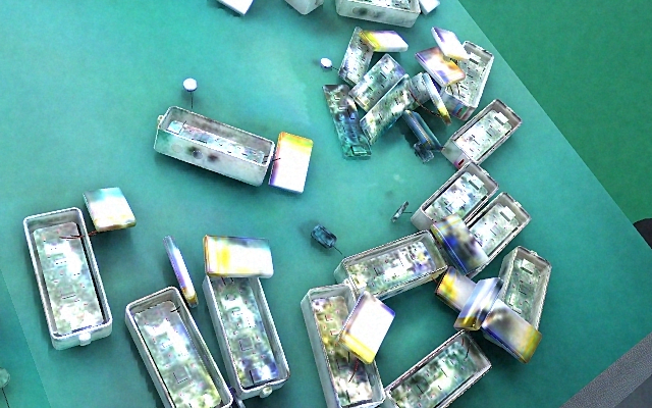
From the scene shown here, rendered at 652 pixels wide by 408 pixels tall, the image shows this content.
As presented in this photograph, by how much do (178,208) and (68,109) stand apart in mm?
79

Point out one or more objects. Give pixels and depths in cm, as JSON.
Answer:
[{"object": "board", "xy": [402, 98], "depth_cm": 37.4}, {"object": "assembly", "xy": [521, 274], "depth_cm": 33.7}]

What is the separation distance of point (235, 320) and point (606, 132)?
4.706 ft

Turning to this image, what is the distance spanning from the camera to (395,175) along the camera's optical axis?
1.171 feet

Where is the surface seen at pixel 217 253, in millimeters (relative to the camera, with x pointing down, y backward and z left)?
(22, -271, 48)

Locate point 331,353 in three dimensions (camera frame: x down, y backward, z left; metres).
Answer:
(0.069, -0.281, -0.003)

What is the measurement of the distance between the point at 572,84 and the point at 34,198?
1503mm

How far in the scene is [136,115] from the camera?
0.324 metres

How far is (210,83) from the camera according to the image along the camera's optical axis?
0.350m

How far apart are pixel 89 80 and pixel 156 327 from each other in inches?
5.77

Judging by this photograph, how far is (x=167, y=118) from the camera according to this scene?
31.3 centimetres

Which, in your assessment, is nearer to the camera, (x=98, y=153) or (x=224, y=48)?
(x=98, y=153)

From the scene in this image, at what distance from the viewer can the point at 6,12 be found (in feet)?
1.089

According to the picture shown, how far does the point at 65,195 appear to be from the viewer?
0.949ft

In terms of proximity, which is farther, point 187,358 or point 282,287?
point 282,287

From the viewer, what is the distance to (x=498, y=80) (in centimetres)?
43.0

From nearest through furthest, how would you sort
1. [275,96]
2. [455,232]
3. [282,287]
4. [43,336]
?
[43,336] → [282,287] → [455,232] → [275,96]

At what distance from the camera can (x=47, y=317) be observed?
244 mm
